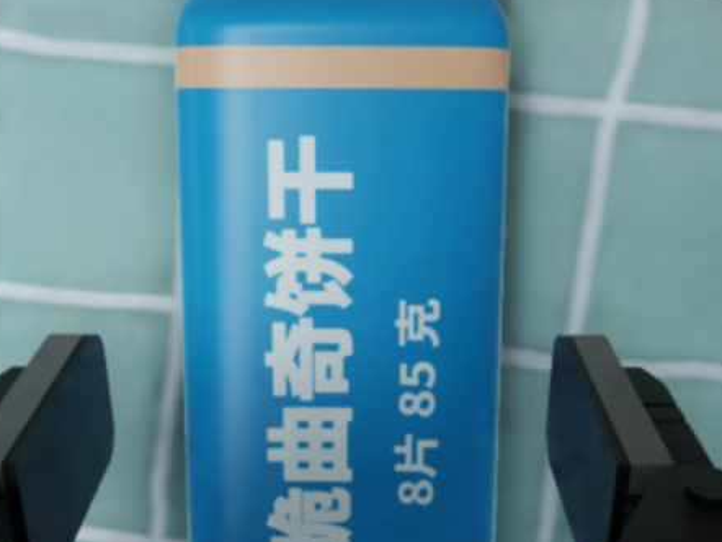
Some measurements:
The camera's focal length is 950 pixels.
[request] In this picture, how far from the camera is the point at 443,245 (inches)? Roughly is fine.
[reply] Somewhere near 6 inches.
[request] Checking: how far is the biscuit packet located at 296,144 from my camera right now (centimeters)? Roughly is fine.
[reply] About 14 centimeters.
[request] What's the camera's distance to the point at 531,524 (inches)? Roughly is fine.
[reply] The camera is 7 inches from the point at 531,524.
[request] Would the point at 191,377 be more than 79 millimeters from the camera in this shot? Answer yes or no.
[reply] Yes
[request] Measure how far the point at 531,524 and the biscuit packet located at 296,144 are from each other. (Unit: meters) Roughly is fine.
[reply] They're about 0.09 meters apart.
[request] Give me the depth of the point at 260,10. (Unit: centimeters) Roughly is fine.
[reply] The depth is 14 centimeters.
